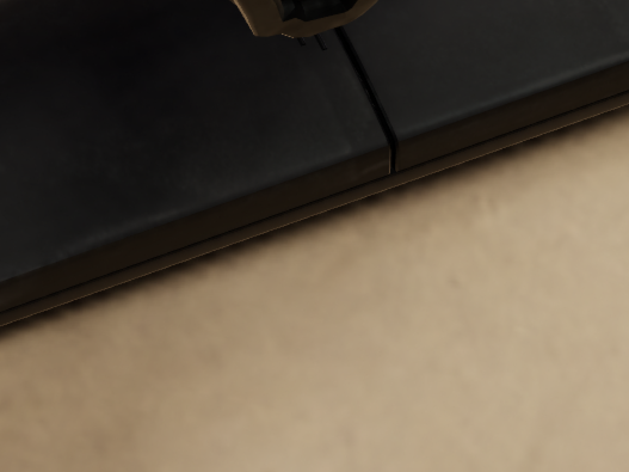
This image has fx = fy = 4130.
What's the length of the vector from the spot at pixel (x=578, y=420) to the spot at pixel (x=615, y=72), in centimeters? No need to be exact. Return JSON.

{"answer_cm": 4}

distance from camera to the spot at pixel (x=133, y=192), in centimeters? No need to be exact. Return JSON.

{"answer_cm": 46}

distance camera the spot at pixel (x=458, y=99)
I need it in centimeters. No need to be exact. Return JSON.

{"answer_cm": 47}

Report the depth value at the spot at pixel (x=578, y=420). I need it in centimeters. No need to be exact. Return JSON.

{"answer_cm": 46}

